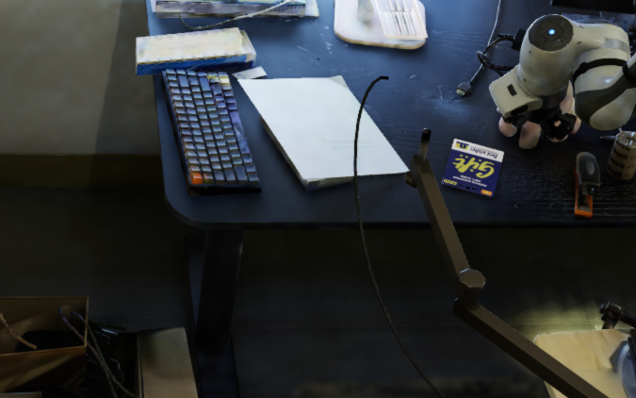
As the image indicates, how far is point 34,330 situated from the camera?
2994 mm

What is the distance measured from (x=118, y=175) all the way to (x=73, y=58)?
1.139 ft

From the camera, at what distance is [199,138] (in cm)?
266.1

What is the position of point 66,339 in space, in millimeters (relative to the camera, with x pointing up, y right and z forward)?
(-266, -476, 2981)

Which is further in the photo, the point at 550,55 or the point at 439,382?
the point at 439,382

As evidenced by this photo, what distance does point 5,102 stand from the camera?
137.40 inches

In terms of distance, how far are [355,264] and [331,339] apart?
0.252m

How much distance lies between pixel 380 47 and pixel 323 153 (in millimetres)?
390

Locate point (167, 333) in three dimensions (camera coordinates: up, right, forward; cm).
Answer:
(-26.4, -29.6, 308.7)

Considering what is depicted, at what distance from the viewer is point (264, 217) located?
2.581 metres

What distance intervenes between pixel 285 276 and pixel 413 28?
770mm

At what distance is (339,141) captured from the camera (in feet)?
8.936

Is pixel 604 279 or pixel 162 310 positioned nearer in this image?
pixel 162 310

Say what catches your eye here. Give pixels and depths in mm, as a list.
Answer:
- dark blue gift card (469,157): 2762 mm
- white paper sheet (309,104): 2790 mm
- slatted tray (420,33): 3019 mm
- keyboard (201,104): 2737 mm

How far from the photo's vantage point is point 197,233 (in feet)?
11.617

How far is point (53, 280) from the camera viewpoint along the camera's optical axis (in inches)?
135.11

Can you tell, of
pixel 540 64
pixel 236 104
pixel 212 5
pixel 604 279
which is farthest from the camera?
pixel 604 279

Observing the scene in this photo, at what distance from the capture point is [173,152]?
2677 millimetres
